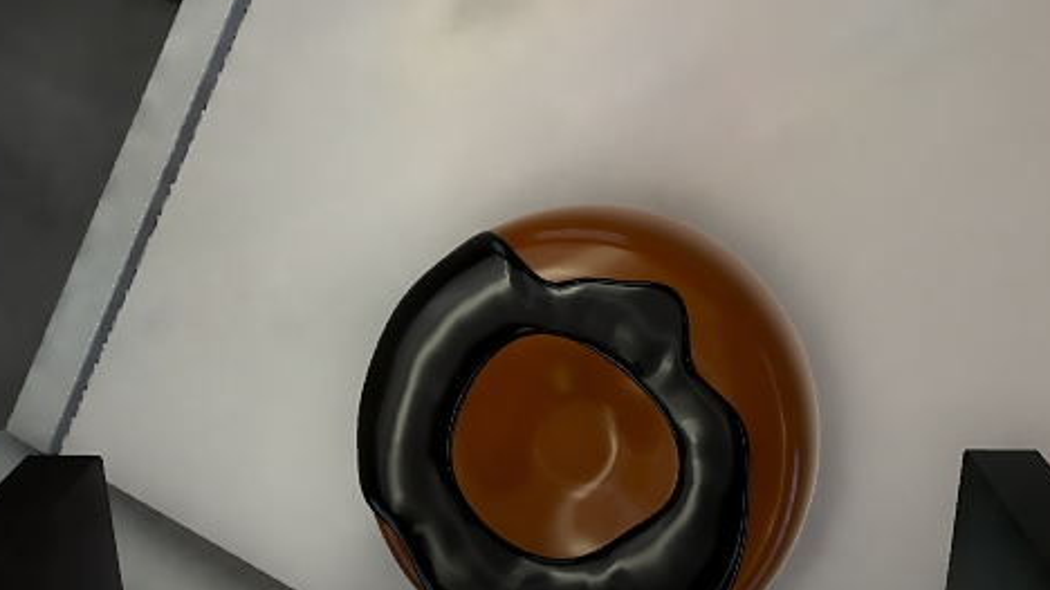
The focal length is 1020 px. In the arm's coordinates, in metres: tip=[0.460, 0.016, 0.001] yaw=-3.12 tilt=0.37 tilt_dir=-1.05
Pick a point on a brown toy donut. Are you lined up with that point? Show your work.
Brown toy donut: pixel (512, 434)
Where the gripper would land: (554, 450)
Error right in the picture: about -0.005 m
Error up in the picture: about 0.002 m
Picture right, in the arm's axes = (cos(yaw), sin(yaw)) = (cos(-3.12), sin(-3.12)) = (-1.000, -0.022)
Picture up, in the arm's axes = (-sin(yaw), cos(yaw)) = (0.022, -1.000)
Move = error right * picture right + error up * picture up = -0.005 * (-1.000, -0.022) + 0.002 * (0.022, -1.000) = (0.005, -0.002) m
Target = tip + move = (0.460, 0.016) + (0.005, -0.002) = (0.465, 0.014) m
Length of the move = sqrt(0.005^2 + (-0.002)^2) = 0.005 m
Lined up (within 0.02 m)? 0.005 < 0.02, so yes
